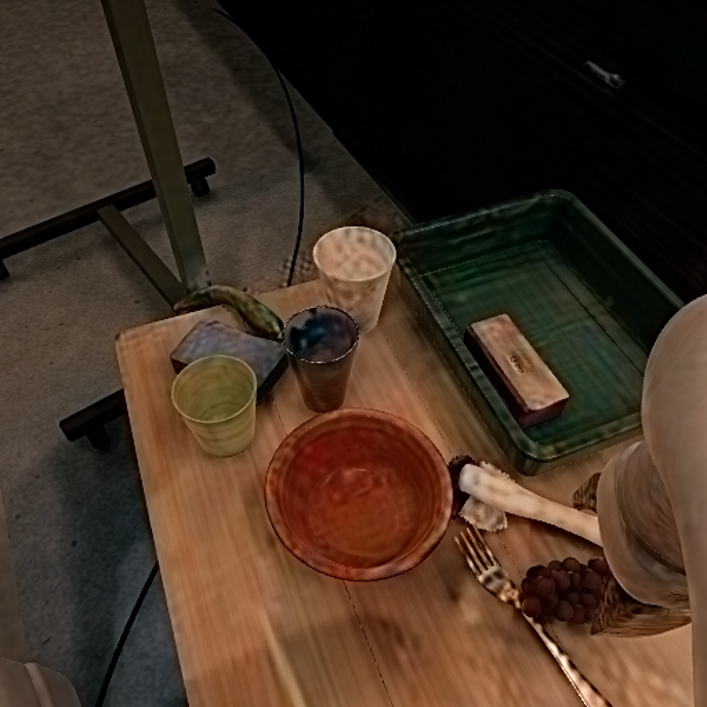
Camera distance of the spot at (385,242)? Report lengths in centimeters. Answer in a sentence.
I'd say 70.8 cm.
Going by depth from the camera, is the wheeled stand located at (152,94) the nearer one relative to the green cup located at (203,398)? Return a boolean.
false
How far does the camera sit from the metal utensil located at (499,586)? Report lengths in centimeters. Tell me briefly.
Somewhere near 56.3 cm.
For this image, is the dark cup located at (321,367) less than 47 cm away from the camera? Return a boolean.
false
What distance separates the green long vegetable located at (269,323) from the camera? Report lengths in centimeters. Tell me briefly.
Estimated at 73.1 cm.
